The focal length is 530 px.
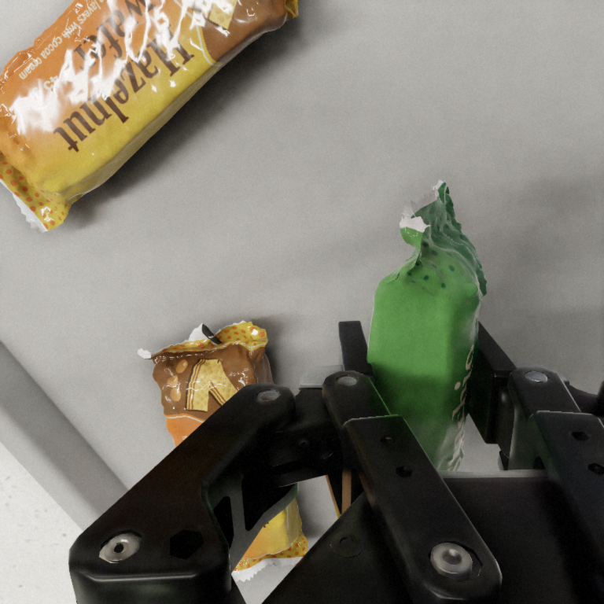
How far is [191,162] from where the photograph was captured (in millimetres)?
194

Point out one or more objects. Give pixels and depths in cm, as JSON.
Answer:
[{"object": "green packet", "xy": [437, 349], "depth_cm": 12.6}]

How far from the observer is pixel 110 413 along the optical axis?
0.23m

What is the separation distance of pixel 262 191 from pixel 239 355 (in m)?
0.06

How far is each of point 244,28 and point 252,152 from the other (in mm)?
46

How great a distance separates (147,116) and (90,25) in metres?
0.03

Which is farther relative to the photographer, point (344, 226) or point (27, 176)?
point (344, 226)

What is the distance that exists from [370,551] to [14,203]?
184 millimetres

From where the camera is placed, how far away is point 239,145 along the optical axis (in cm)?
19.1

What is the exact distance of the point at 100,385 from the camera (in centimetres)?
22.8

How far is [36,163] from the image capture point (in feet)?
0.55

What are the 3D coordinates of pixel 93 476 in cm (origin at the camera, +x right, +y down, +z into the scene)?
(-9.3, 7.8, 23.7)

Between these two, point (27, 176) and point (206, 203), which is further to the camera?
point (206, 203)

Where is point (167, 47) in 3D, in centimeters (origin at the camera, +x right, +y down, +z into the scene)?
(-4.0, -7.5, 15.6)

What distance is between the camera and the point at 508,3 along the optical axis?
174 mm

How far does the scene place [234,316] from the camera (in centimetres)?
21.6

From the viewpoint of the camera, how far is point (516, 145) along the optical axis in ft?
0.63
